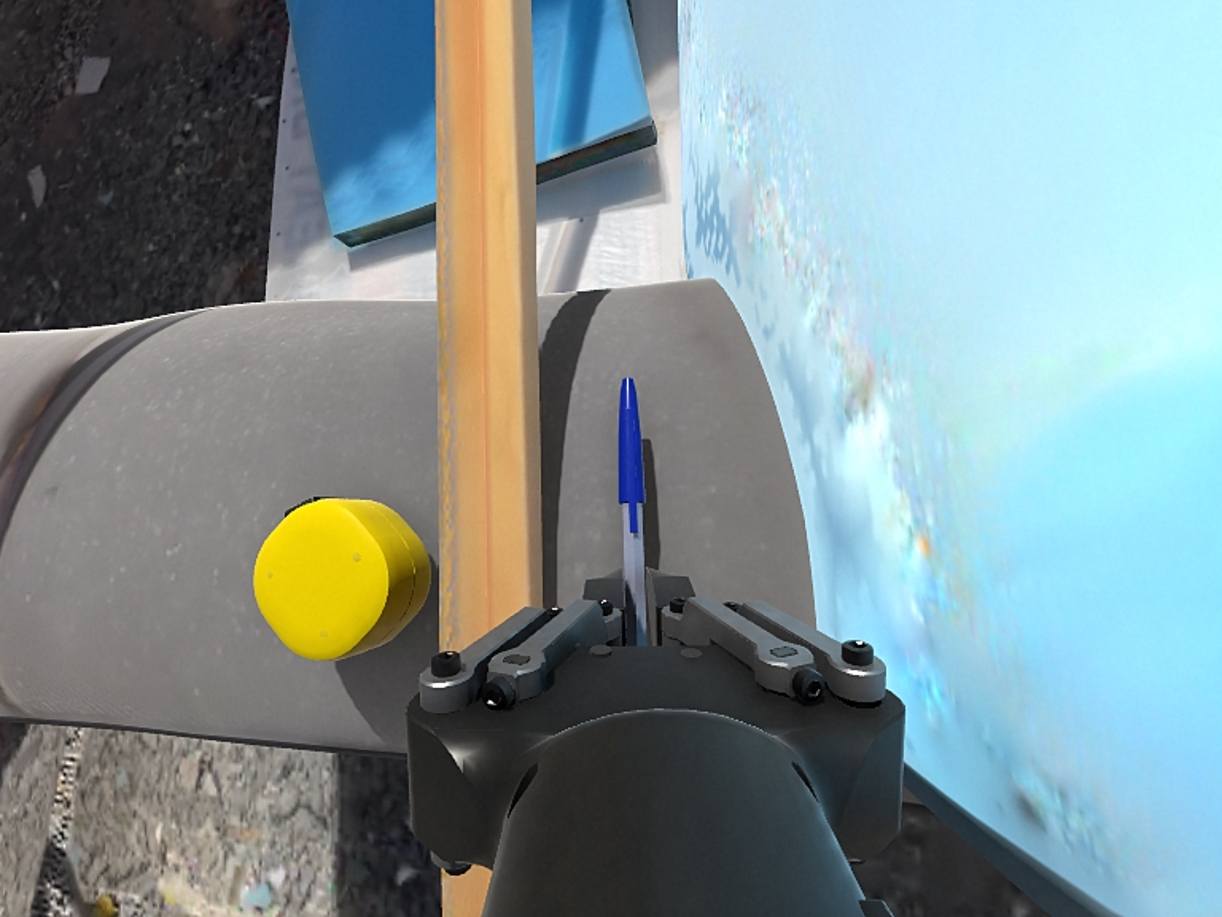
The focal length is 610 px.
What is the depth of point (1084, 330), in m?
0.11
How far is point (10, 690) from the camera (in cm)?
34.4
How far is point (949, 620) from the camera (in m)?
0.14
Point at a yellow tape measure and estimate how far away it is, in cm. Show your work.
Pixel: (373, 578)
Edge pixels: (283, 520), (397, 635)
Apparent size = sqrt((397 - 283)^2 + (635 - 520)^2) = 162 px
Physical size: about 6.5 cm
Distance from the camera = focal length * physical size / apparent size = 610 * 6.5 / 162 = 24.5 cm
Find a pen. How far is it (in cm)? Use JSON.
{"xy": [635, 604], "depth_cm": 22.1}
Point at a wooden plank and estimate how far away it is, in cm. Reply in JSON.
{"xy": [498, 123], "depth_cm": 23.4}
